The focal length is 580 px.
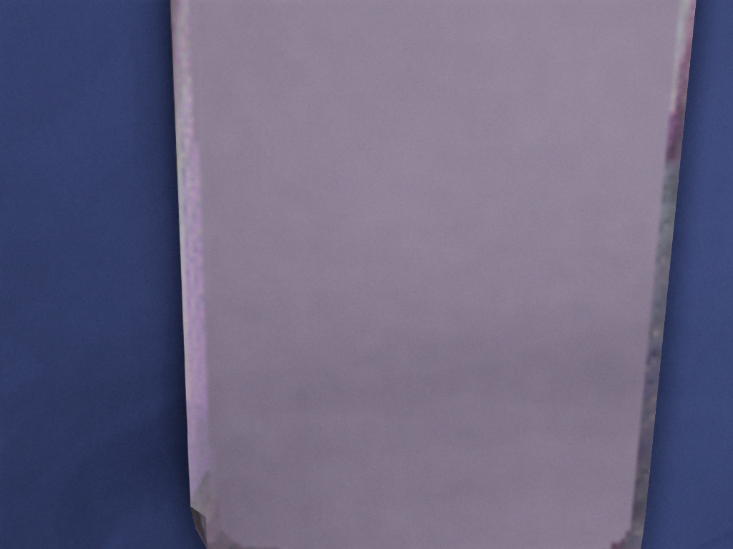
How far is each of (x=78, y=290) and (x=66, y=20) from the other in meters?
0.04

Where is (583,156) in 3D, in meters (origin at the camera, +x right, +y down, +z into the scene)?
(0.031, -0.017, 0.085)

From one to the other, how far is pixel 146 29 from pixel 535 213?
0.07m

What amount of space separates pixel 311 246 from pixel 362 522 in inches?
1.81

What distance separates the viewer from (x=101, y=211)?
0.10m

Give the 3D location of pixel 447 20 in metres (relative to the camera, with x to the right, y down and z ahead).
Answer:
(0.011, -0.036, 0.082)

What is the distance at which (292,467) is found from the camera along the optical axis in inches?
3.69

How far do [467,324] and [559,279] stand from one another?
0.01m

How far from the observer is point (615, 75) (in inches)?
3.26

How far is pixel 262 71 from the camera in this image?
3.30 inches

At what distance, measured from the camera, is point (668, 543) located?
0.11 meters

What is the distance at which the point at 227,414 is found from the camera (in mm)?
92

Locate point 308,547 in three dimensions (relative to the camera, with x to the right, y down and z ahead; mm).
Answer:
(-10, 45, 96)

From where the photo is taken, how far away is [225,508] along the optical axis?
0.10 meters

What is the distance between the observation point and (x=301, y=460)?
9.3 cm

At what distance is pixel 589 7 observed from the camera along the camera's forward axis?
0.267 feet

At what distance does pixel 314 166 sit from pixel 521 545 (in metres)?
0.07
